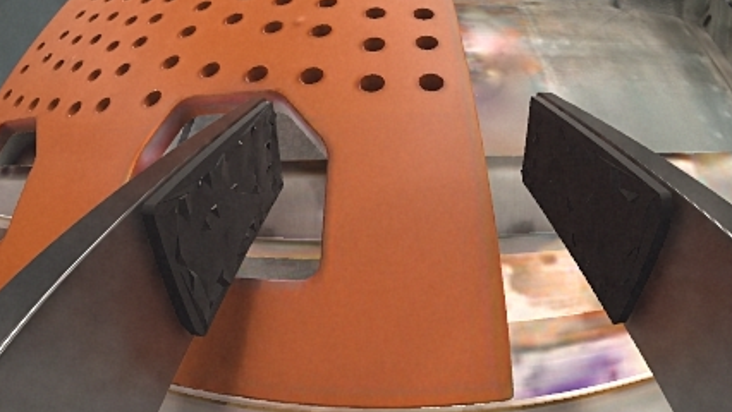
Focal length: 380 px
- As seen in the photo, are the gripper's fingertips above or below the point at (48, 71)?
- Below
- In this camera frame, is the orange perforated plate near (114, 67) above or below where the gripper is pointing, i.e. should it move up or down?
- Up
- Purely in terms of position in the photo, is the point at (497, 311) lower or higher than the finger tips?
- Lower
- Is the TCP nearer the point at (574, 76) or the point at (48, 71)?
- The point at (48, 71)
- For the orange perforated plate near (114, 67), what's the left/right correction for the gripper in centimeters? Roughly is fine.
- 12 cm left
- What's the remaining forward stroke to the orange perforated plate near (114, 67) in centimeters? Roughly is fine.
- 5 cm
